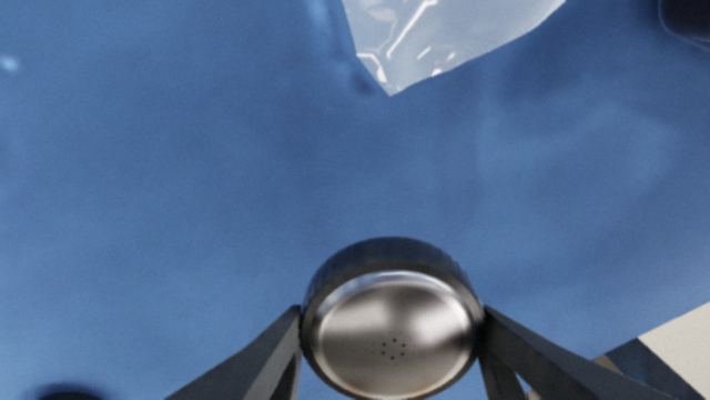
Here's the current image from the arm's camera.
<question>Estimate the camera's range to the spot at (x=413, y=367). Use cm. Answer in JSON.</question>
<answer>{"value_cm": 10.6}</answer>
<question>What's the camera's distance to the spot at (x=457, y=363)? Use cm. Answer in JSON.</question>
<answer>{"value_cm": 10.8}</answer>
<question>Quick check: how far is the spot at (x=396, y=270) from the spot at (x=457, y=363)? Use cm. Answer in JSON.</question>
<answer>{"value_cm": 3.8}</answer>
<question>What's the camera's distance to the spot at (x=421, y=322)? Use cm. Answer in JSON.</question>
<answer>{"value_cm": 10.0}</answer>
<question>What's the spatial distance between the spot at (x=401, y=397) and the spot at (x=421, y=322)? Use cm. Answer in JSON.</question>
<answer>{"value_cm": 3.1}</answer>
